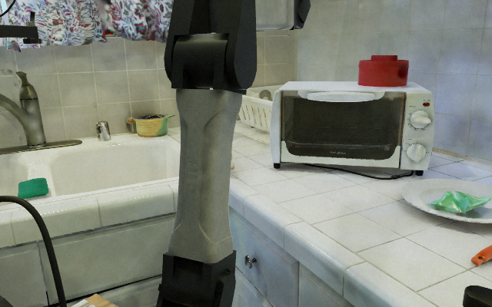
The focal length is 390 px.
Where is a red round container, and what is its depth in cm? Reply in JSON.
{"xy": [373, 67], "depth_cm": 94.8}
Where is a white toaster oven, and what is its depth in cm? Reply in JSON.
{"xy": [320, 134], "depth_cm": 93.5}
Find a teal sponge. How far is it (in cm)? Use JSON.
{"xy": [32, 184], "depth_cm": 94.4}
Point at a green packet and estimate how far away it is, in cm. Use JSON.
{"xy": [460, 200], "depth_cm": 70.5}
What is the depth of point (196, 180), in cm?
44.1
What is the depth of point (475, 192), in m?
0.781
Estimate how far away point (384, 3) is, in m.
1.214
